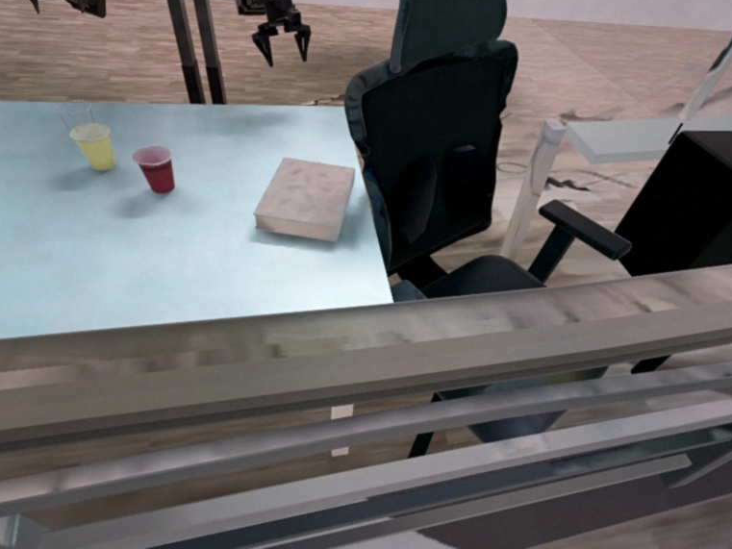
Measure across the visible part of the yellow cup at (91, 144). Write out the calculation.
Real size ≈ 9.8 cm
Endpoints: (88, 124), (96, 170)
Apparent size = √((96 - 88)² + (170 - 124)²) = 47 px
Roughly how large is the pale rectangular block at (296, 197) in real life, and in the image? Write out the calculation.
Real size ≈ 17.4 cm
Endpoints: (264, 192), (347, 205)
Apparent size = √((347 - 264)² + (205 - 192)²) = 84 px
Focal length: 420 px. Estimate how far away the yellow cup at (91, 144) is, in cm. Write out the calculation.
Distance from the camera = focal length × real size / apparent size = 420 × 9.8 / 47 = 87.6 cm
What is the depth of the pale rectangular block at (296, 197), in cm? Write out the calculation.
Distance from the camera = focal length × real size / apparent size = 420 × 17.4 / 84 = 87.0 cm
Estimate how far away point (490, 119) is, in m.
1.141
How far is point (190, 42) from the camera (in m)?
1.718
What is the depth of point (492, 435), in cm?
94.1
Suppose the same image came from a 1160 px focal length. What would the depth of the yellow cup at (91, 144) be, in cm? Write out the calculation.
Distance from the camera = focal length × real size / apparent size = 1160 × 9.8 / 47 = 241.9 cm
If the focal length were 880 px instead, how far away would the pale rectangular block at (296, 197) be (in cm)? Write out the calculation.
Distance from the camera = focal length × real size / apparent size = 880 × 17.4 / 84 = 182.3 cm
